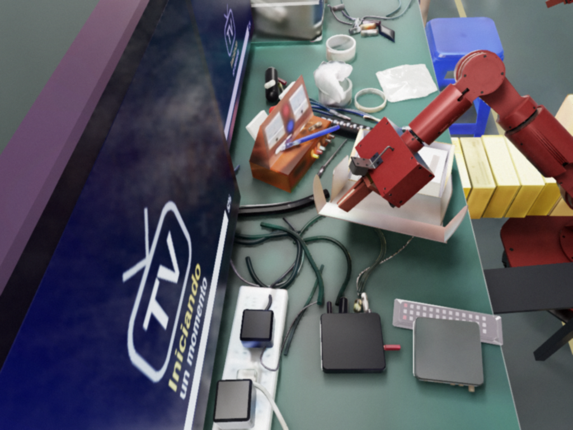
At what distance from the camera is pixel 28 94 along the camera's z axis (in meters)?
0.642

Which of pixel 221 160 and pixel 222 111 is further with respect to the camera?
pixel 222 111

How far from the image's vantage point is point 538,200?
135.7cm

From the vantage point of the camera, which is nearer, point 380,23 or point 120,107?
point 120,107

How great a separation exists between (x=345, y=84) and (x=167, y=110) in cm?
78.2

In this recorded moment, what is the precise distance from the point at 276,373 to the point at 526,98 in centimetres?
58.9

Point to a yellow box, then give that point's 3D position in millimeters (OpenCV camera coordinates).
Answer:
(481, 165), at (616, -156, 1350)

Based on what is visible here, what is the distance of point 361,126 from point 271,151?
26.8cm

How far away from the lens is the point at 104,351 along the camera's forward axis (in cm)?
35.4

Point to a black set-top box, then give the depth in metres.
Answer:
(361, 353), 0.735 metres

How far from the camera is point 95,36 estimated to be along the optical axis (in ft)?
1.304

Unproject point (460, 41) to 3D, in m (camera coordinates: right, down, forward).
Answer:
(0.771, -0.768, 1.895)

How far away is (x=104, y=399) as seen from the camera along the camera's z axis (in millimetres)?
354

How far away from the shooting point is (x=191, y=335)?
577mm

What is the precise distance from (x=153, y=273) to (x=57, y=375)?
168 mm

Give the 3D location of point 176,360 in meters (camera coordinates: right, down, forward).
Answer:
(-0.134, 0.178, 0.522)

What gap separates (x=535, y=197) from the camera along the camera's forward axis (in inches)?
52.43

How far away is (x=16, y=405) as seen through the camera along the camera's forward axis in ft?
0.833

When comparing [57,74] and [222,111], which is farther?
[222,111]
